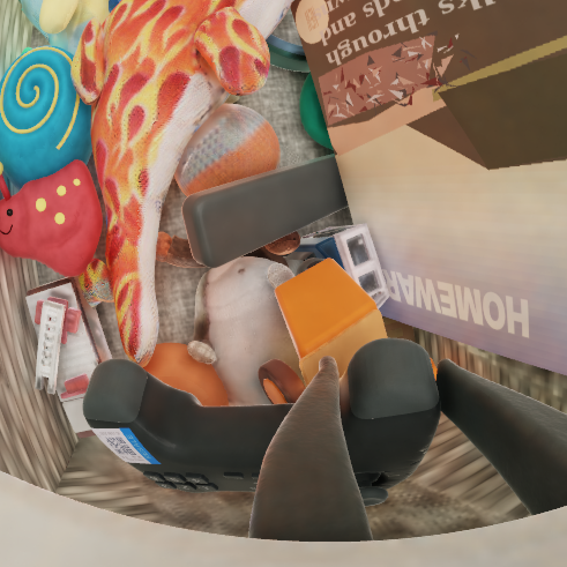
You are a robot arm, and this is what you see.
Fingertips: closer than 30 centimetres to the magazine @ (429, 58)?
Answer: yes
Please find the distance between the flame patterned plush toy @ (158, 91) and the gripper's fingertips.
Answer: 19.2 centimetres
How far away does the dark grey rectangular box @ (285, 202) sit from the point where this was shot?
Answer: 25.2 centimetres
I'm the arm. In my wrist camera, how far is the dark grey rectangular box above or below where I'm pointing?
Answer: up by 7.9 centimetres
left or right for the dark grey rectangular box
Answer: left
